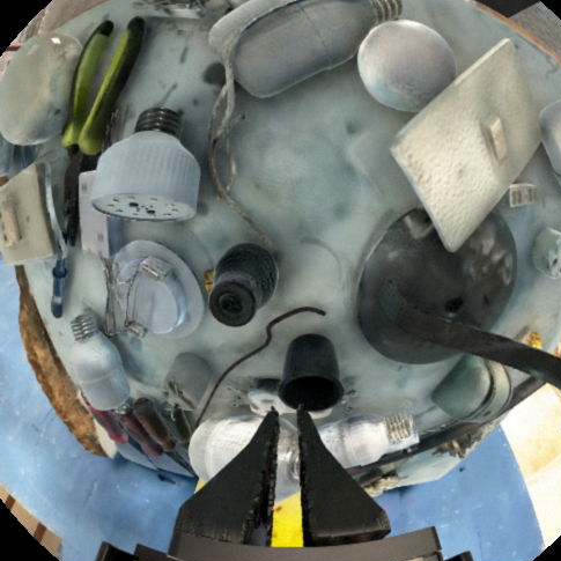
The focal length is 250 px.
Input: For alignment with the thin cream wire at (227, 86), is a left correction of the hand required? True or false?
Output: True
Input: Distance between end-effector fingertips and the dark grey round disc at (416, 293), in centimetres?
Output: Estimated at 10.1 centimetres.
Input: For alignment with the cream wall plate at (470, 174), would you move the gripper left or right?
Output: Right, that's it.
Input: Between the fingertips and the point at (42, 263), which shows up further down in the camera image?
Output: In the camera image, the fingertips appear further down.
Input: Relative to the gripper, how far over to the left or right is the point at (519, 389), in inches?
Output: Should be 10.1 inches to the right.
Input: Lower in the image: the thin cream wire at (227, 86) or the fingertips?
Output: The fingertips are lower in the image.
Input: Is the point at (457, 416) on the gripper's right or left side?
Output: It's right for the point at (457, 416).
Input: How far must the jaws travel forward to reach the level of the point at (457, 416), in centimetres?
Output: 2.5 centimetres along the approach axis.
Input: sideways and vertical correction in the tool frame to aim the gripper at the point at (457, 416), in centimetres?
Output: Move the gripper 14.0 centimetres to the right and 5.7 centimetres down.
